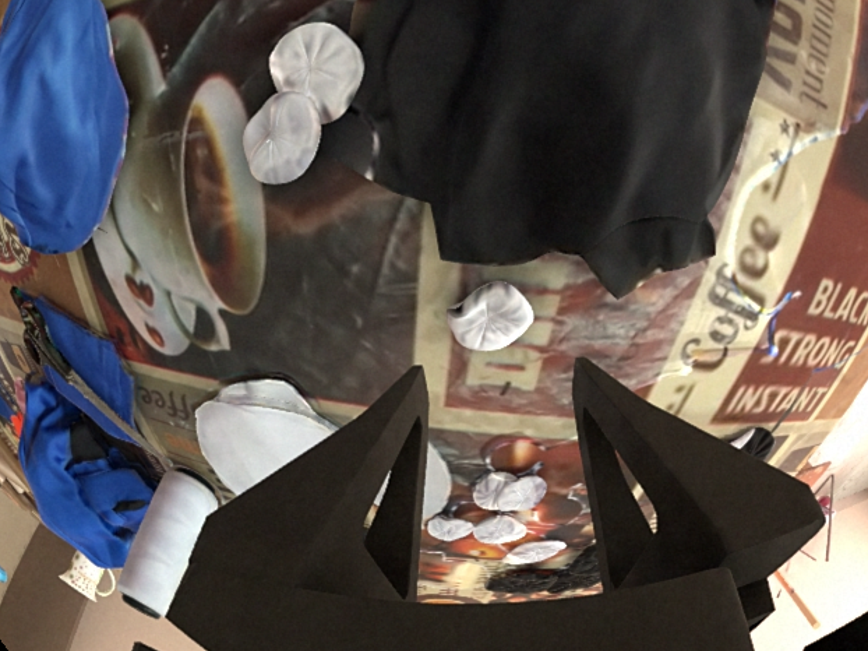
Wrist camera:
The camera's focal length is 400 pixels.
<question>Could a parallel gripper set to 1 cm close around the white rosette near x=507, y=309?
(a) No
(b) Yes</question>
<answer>(a)</answer>
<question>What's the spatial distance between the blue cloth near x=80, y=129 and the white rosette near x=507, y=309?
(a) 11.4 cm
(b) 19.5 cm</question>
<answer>(b)</answer>
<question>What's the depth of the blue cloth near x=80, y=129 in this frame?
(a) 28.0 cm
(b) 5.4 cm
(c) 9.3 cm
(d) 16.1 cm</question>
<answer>(c)</answer>
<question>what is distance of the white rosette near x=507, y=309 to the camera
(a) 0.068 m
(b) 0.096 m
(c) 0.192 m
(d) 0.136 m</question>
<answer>(d)</answer>
